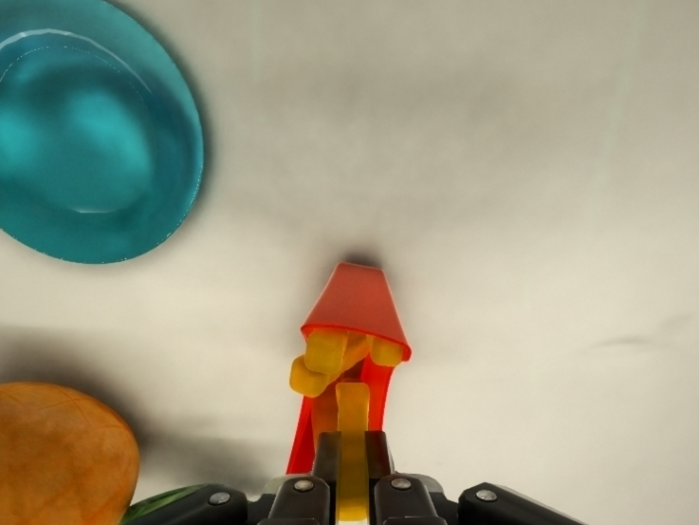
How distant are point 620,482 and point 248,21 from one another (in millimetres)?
287

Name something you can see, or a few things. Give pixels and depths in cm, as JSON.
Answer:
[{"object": "fry", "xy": [328, 354], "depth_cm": 15.4}]

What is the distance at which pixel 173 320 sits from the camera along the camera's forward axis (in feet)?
0.78

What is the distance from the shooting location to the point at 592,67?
18.8 cm

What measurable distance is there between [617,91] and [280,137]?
0.13m

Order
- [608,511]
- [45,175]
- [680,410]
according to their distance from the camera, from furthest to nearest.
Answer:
[608,511] > [680,410] > [45,175]

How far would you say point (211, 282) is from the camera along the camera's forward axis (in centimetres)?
22.9

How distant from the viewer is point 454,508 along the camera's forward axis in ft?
0.38

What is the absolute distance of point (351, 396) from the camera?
0.18 m

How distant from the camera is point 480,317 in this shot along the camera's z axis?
0.760 ft

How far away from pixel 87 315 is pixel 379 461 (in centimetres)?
17.0

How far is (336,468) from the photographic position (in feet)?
0.43

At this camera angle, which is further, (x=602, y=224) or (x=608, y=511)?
(x=608, y=511)

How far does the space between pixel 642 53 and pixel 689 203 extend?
0.215ft

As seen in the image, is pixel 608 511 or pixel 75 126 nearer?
pixel 75 126

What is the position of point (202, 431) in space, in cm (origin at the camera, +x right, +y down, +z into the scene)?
(-7.7, 8.8, 26.4)

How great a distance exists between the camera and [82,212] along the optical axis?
0.22 meters

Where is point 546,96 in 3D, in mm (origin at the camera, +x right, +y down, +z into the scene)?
(76, -64, 192)
